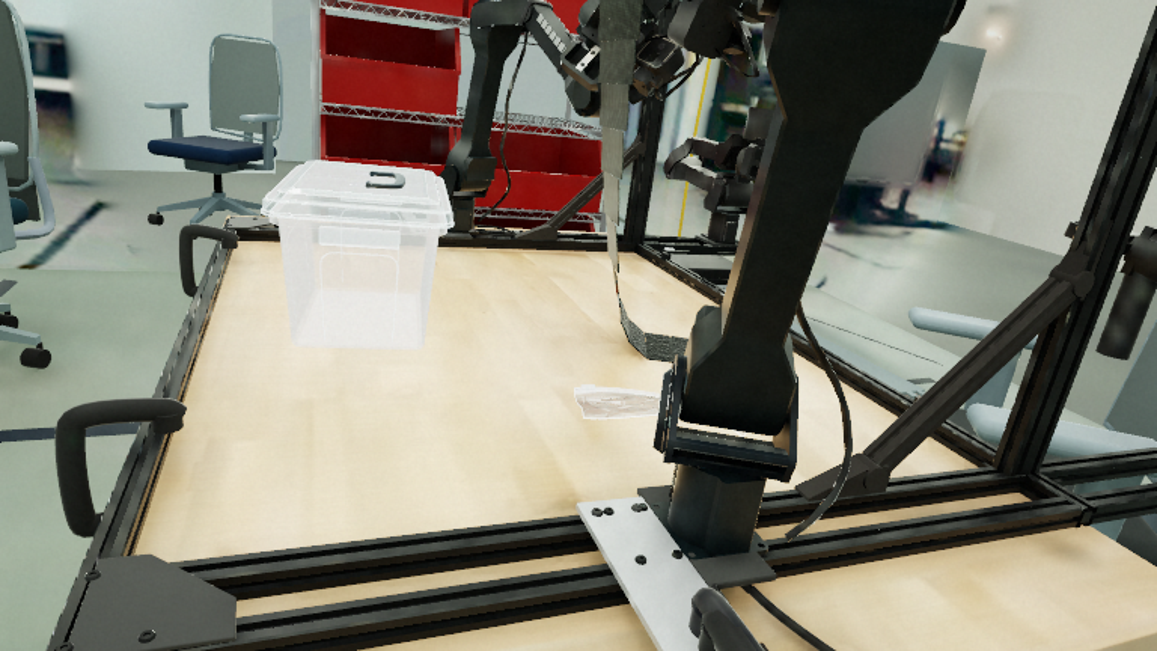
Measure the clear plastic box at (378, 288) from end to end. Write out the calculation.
Physical size ≈ 15.1 cm
Endpoints: (284, 282), (430, 292)
Apparent size = √((430 - 284)² + (292 - 282)²) = 146 px
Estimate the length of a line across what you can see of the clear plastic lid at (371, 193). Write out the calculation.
Physical size ≈ 18.5 cm
Endpoints: (274, 187), (448, 199)
Apparent size = √((448 - 274)² + (199 - 187)²) = 174 px
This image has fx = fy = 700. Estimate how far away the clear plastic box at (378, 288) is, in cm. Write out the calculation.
Depth = focal length × physical size / apparent size = 700 × 15.1 / 146 = 72.4 cm
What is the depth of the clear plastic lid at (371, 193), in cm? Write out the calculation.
Depth = focal length × physical size / apparent size = 700 × 18.5 / 174 = 74.4 cm
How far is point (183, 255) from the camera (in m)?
1.030
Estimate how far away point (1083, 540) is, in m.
0.593
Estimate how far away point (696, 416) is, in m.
0.471
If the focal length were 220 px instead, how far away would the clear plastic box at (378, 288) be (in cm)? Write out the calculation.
Depth = focal length × physical size / apparent size = 220 × 15.1 / 146 = 22.8 cm
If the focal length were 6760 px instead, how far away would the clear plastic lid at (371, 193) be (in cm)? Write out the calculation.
Depth = focal length × physical size / apparent size = 6760 × 18.5 / 174 = 718.7 cm
